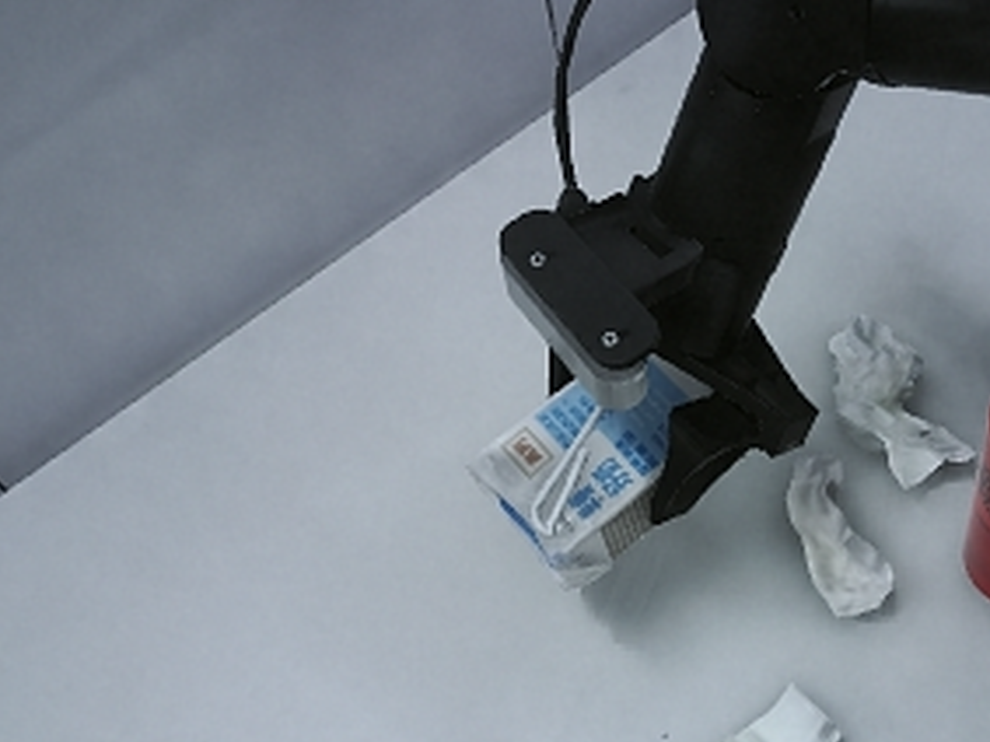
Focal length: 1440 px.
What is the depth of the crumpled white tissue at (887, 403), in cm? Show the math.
Physical span: about 8.6 cm
Opposite edges: (845, 329), (927, 472)
Span in pixels = sqrt((927 - 845)^2 + (472 - 329)^2) = 165 px
Depth = focal length * physical span / span in pixels = 1440 * 8.6 / 165 = 75.1 cm
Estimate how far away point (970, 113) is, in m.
0.847
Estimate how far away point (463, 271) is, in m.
0.836
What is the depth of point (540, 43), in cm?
85.0
